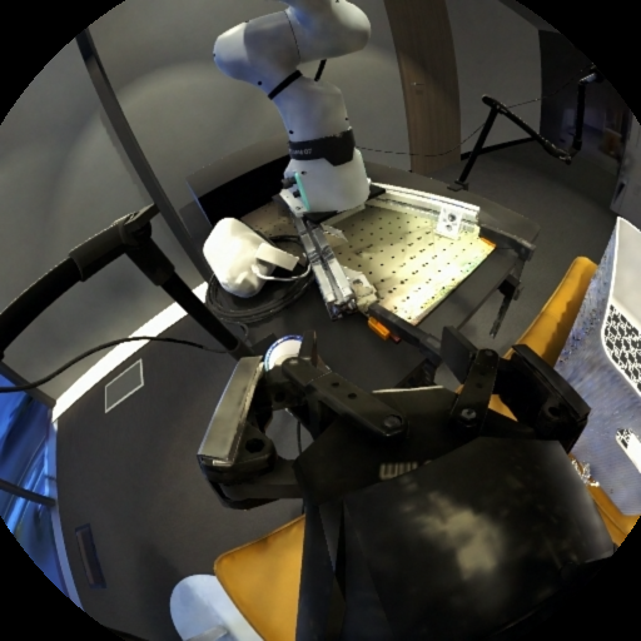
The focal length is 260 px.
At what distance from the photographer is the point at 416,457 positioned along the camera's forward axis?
0.063 meters

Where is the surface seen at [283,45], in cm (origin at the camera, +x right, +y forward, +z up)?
(-5.3, 21.6, 39.4)

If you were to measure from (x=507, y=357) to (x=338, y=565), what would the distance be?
1.308ft

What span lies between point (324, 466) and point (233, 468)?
0.026 metres

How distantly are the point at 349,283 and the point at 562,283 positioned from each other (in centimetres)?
47.1

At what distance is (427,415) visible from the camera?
0.261ft

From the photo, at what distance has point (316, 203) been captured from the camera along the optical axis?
43.7 cm

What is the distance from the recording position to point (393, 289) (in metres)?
0.363

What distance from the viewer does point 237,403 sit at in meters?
0.082

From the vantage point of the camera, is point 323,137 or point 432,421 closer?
point 432,421

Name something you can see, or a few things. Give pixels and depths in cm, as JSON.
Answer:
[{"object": "white rounded box", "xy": [237, 253], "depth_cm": 34.5}]

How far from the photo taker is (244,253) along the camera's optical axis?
0.342 m

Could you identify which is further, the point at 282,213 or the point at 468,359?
the point at 282,213

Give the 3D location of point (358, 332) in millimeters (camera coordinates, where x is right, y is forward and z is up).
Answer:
(50, 338, -16)

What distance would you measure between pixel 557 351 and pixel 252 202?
0.752 m

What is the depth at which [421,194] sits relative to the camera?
44.1 cm

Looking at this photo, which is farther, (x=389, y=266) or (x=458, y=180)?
(x=458, y=180)

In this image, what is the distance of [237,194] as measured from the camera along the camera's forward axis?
58.6 cm
